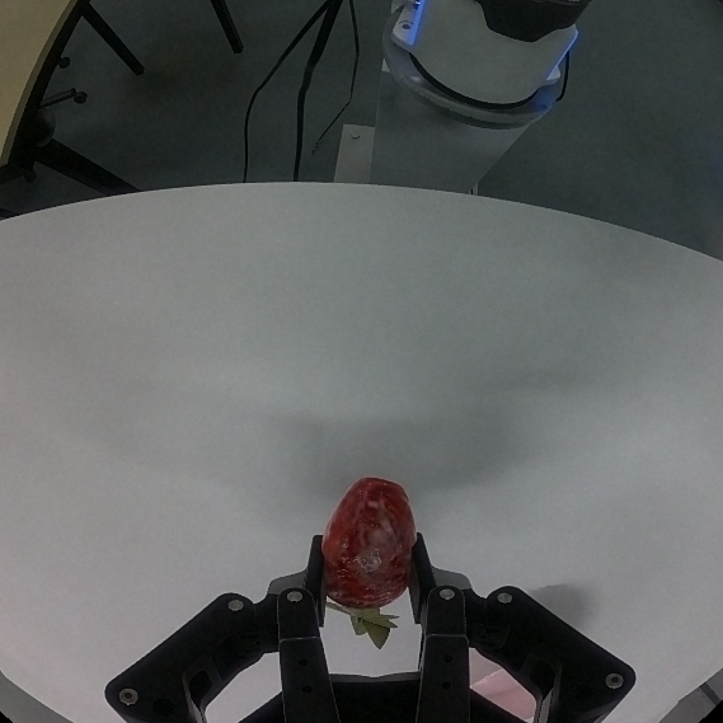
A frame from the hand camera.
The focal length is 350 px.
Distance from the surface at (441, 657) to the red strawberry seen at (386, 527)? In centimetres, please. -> around 5.9 centimetres
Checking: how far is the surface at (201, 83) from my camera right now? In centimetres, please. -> around 82.1 centimetres
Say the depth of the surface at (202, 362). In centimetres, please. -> around 16.7 centimetres
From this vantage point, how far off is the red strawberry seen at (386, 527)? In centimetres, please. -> around 12.4 centimetres
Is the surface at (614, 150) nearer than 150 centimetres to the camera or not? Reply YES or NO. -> YES
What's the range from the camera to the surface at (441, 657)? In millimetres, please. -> around 67 millimetres
